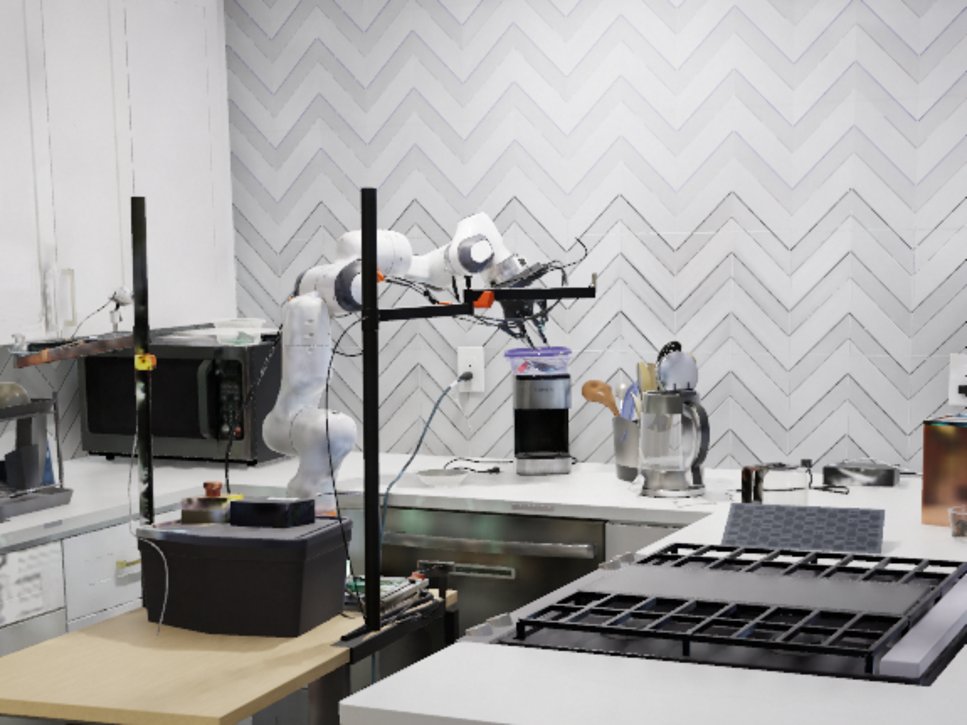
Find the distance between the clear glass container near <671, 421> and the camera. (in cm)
Close to 401cm.
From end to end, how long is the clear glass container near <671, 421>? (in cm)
Around 32cm long.
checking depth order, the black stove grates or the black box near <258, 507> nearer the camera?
The black stove grates is closer.
